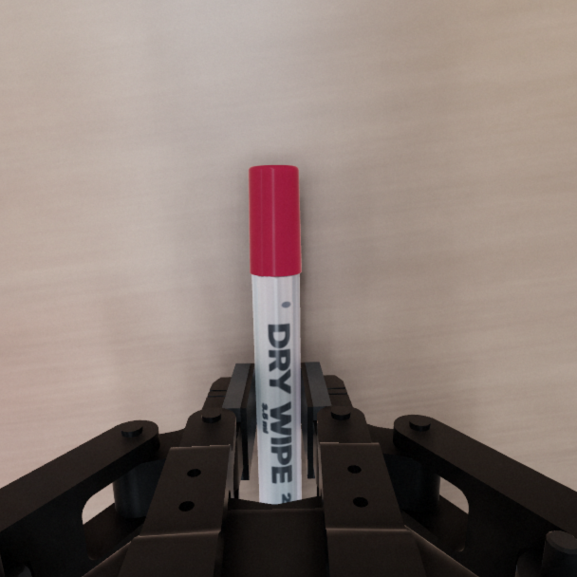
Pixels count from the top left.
Prompt: Looking at this photo, what's the depth of the red capped marker seen at (274,355)?
Response: 140 mm

Prompt: Looking at this photo, what's the depth of the surface at (106,469)?
Response: 90 mm

Prompt: Looking at this photo, what's the depth of the surface at (522,545)?
Response: 77 mm

Prompt: Looking at this photo, what's the depth of the surface at (105,552)?
Response: 91 mm

Prompt: Looking at this photo, what's the depth of the surface at (412,517)?
Response: 101 mm

